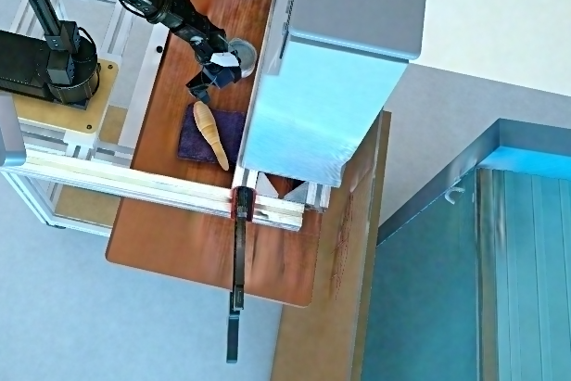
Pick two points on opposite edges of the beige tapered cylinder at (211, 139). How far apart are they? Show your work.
Physical size ≈ 11.3 cm
Endpoints: (198, 101), (219, 162)
Size in the image = √((219 − 198)² + (162 − 101)²) = 65 px
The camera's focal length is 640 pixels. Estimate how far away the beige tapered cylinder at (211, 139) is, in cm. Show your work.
Distance = focal length × physical size / size in the image = 640 × 11.3 / 65 = 111.3 cm
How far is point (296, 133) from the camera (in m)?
0.897
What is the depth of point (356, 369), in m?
1.138
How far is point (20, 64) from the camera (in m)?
1.060
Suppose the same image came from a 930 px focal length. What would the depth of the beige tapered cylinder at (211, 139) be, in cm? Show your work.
Distance = focal length × physical size / size in the image = 930 × 11.3 / 65 = 161.7 cm
